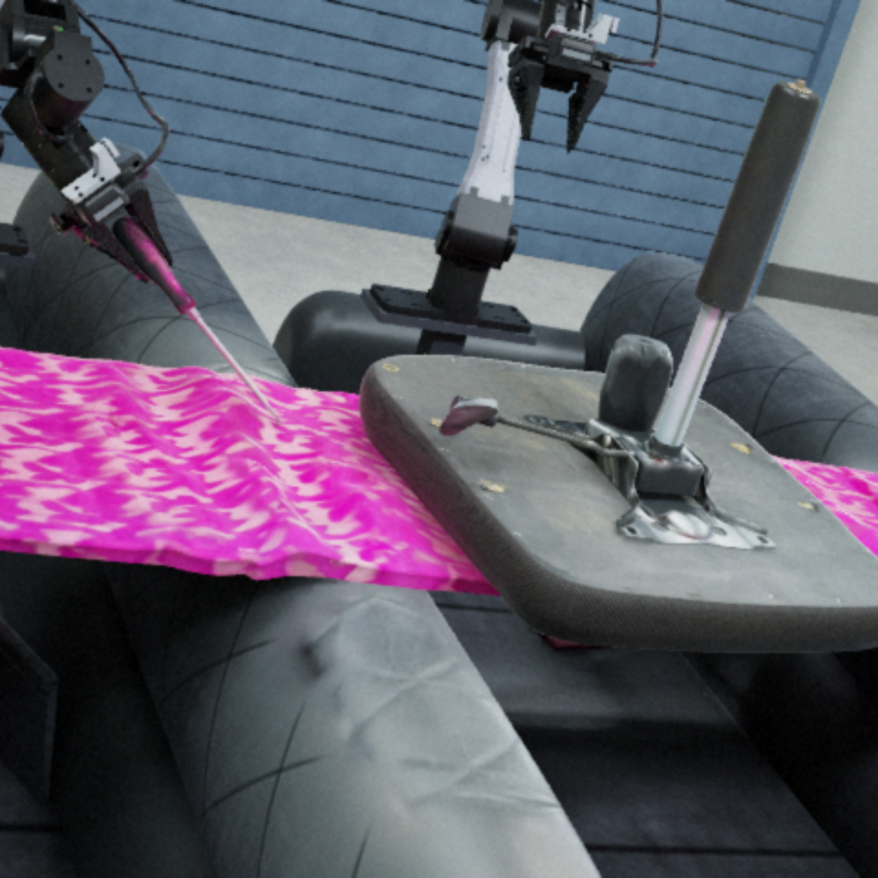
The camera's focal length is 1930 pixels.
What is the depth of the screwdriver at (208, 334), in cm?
183.3
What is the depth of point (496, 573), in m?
1.678
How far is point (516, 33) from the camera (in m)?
2.330
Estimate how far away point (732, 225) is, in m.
1.755
